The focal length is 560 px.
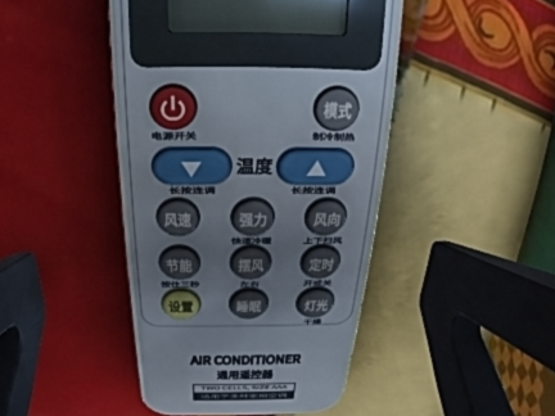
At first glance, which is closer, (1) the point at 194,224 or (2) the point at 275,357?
(1) the point at 194,224

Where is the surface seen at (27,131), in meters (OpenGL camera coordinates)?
(-0.055, 0.017, -0.114)

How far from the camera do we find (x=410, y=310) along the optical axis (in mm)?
150

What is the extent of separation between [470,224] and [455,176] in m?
0.015

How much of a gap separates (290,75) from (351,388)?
103 millimetres

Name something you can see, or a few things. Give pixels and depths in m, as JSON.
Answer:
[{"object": "remote control", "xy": [248, 138], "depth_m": 0.105}]

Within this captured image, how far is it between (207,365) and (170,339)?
0.040 feet

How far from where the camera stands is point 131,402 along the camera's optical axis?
15.7 centimetres

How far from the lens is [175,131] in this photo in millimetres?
103

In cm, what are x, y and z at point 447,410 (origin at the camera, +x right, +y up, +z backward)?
(3.0, -3.4, -8.8)

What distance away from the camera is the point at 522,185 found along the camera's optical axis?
0.445ft

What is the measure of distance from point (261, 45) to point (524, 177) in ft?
0.261

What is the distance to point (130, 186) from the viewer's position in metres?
0.107

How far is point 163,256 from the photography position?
114 millimetres

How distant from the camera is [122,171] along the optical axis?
0.105 meters

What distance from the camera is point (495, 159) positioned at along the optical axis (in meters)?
0.131
